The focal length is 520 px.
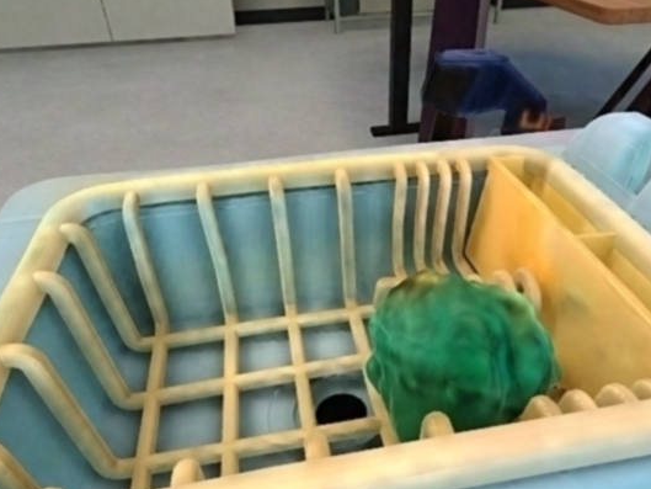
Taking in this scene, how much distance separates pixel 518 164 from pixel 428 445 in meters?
0.14

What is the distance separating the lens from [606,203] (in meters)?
0.16

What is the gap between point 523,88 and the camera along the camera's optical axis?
369 mm

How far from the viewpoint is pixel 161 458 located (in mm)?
159

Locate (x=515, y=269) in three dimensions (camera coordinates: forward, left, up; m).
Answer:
(0.180, -0.068, -0.009)

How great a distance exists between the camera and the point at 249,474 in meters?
0.09

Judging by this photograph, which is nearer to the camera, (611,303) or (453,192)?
(611,303)

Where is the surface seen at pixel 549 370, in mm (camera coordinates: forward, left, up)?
(113, -51, -28)

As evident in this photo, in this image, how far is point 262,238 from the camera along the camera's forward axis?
0.665 feet

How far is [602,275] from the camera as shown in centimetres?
13.8

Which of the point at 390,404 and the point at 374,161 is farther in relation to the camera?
the point at 374,161

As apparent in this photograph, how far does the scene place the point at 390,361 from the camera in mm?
134

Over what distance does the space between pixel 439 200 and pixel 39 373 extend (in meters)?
0.14

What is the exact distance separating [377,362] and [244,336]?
0.275 ft

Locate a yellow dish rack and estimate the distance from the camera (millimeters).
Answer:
[645,339], 123 millimeters

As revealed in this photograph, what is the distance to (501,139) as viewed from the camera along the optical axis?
22.8 cm

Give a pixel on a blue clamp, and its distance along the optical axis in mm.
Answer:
(478,72), 362 mm

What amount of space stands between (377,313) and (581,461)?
0.197ft

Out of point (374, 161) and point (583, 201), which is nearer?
point (583, 201)
